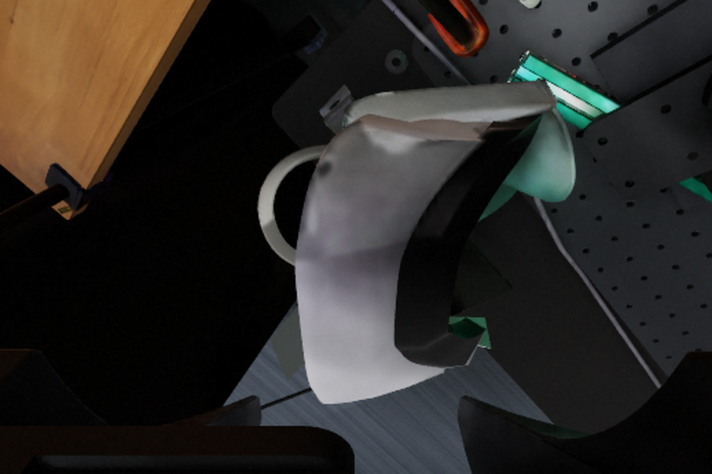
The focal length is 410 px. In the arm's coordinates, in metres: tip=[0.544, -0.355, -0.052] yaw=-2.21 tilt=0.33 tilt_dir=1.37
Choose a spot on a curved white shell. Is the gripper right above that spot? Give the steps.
Curved white shell: at (370, 276)
Spot straight below the gripper: (389, 315)
Offset right in the picture ~ -0.008 m
Offset up in the picture ~ 0.028 m
Picture right, in the arm's axes = (cos(yaw), sin(yaw)) = (cos(-2.21), sin(-2.21)) = (-0.597, -0.803)
Picture up, in the arm's axes = (-sin(yaw), cos(yaw)) = (0.803, -0.597)
Move = offset right * picture right + offset up * picture up = -0.008 * (-0.597, -0.803) + 0.028 * (0.803, -0.597) = (0.027, -0.010) m
Target = tip + move = (0.544, -0.355) + (0.027, -0.010) = (0.571, -0.365) m
Length of the move = sqrt(0.027**2 + (-0.010)**2) = 0.029 m
Lined up (within 0.02 m)? 0.029 >= 0.02, so no
